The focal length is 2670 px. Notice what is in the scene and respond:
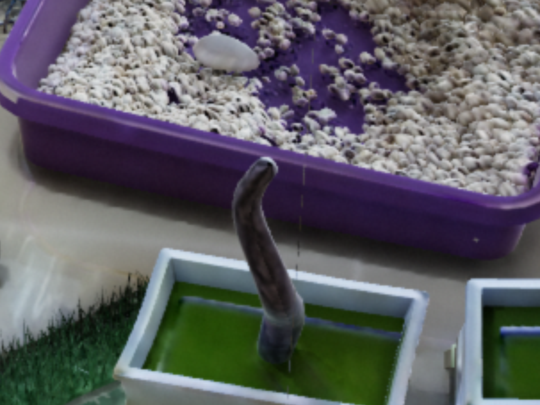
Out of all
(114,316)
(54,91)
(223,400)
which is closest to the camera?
(223,400)

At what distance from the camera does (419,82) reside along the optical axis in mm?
1197

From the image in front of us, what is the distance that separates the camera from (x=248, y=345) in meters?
1.026

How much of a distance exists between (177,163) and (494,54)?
169 millimetres

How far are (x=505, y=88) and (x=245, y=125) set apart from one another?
0.120 metres

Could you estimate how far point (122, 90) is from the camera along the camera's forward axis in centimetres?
116.8

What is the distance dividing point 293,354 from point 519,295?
0.094m

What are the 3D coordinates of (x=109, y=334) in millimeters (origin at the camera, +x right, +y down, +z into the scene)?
(-65, 53, 1078)

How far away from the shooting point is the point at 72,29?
3.941ft

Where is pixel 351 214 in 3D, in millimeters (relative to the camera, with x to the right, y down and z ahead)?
(34, 5, 1121)

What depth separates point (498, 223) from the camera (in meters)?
1.090

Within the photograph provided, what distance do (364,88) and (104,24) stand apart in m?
0.120

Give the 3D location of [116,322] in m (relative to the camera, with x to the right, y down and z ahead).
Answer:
(-0.061, 0.048, 1.069)

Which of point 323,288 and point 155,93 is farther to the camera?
point 155,93

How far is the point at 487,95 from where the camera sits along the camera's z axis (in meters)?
1.183

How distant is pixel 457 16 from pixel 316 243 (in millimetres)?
154

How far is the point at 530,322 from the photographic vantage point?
1.044 metres

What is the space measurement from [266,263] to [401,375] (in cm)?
8.4

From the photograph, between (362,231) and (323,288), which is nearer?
(323,288)

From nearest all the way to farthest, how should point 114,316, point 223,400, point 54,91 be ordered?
point 223,400
point 114,316
point 54,91

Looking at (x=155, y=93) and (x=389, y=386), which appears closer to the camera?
(x=389, y=386)

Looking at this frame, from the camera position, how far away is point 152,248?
1.123m

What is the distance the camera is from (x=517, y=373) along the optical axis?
1.022 m
